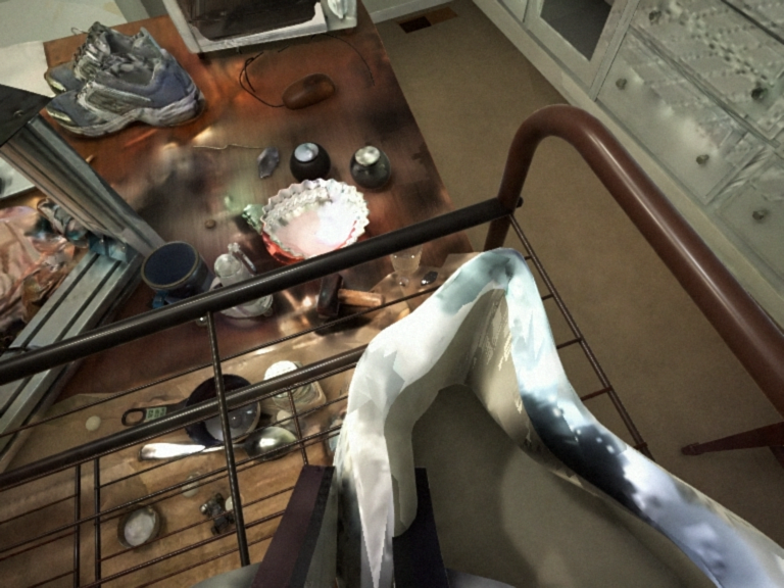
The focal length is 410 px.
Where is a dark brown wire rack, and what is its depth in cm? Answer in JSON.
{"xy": [748, 349], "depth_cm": 12.7}
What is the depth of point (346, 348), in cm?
56.2
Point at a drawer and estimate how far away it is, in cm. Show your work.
Pixel: (651, 89)
Opposite edges: (616, 56), (735, 175)
Apparent span = sqrt((735 - 616)^2 + (175 - 56)^2) = 168 px
Actual span: about 62.6 cm
Depth = focal length * actual span / apparent span = 410 * 62.6 / 168 = 152.8 cm
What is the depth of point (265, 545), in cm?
45.3
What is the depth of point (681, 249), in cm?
14.2
